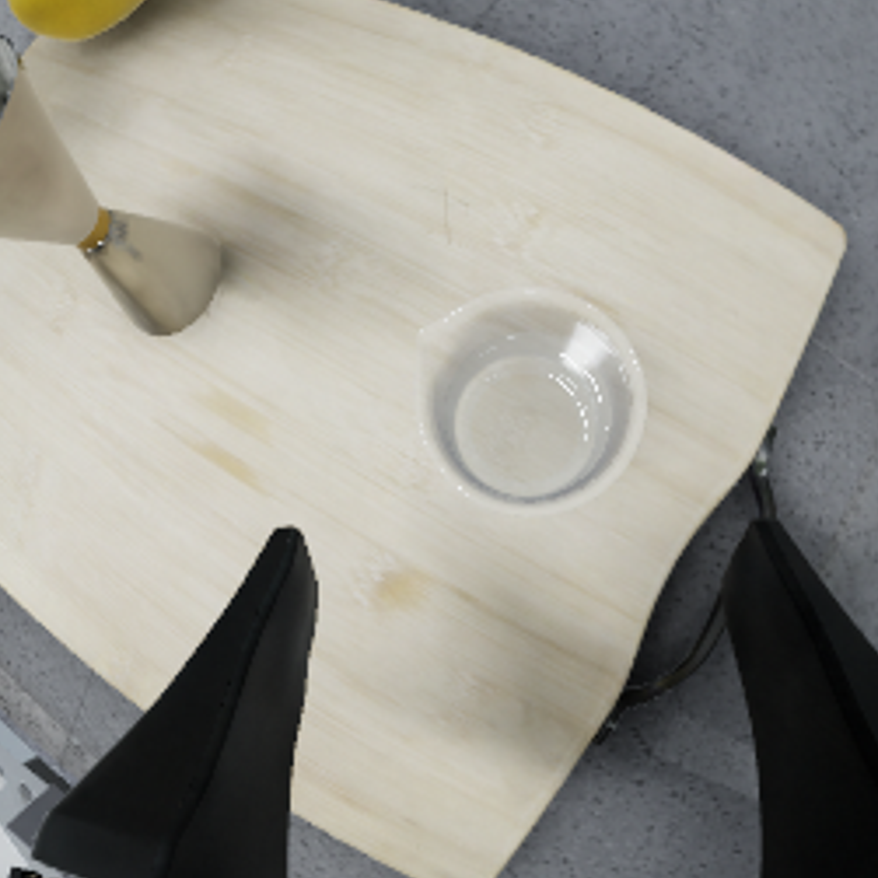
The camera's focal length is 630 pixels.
How much is the width of the clear beaker? Write numbers in words.
forty-nine millimetres
Estimate the camera's range to the clear beaker. Write numbers in words.
one hundred fifty-eight millimetres
